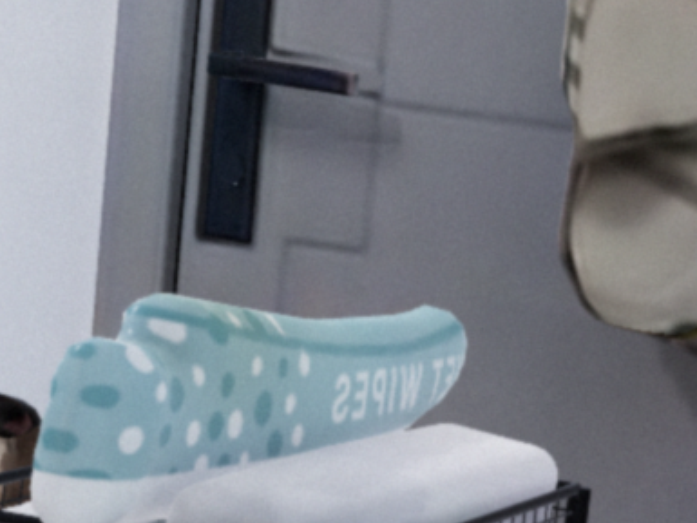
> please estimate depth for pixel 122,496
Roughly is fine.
1.0 m
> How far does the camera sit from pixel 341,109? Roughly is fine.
2.6 m
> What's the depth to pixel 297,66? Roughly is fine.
2.6 m
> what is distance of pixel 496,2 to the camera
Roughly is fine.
2.6 m
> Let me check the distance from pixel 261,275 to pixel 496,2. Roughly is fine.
0.3 m
